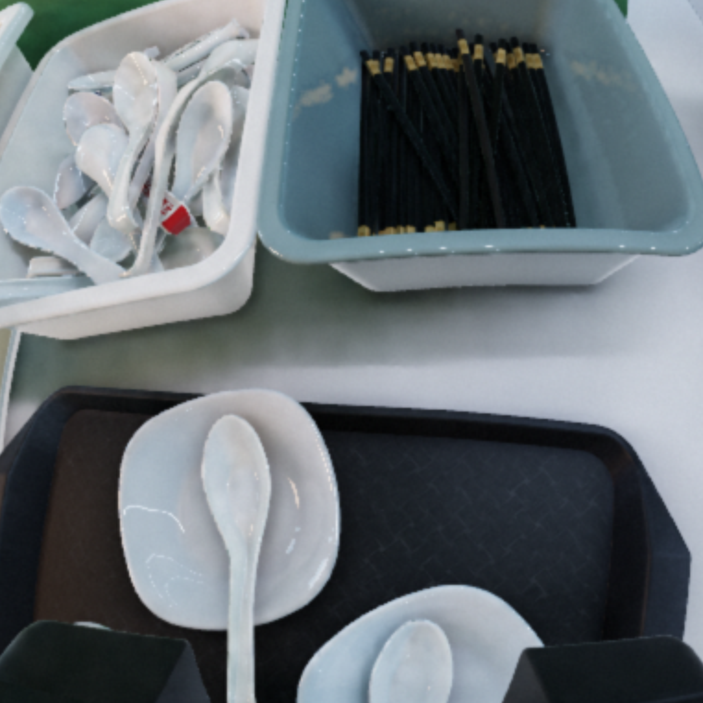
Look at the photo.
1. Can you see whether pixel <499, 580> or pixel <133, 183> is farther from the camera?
pixel <133, 183>
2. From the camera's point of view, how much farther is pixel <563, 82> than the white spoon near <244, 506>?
about 3.6 inches
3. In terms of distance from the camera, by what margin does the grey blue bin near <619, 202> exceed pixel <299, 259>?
about 2.2 inches
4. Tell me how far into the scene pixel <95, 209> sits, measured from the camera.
about 13.0 inches
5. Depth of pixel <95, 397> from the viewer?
about 12.8 inches
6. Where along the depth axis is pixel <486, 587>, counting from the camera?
about 10.0 inches
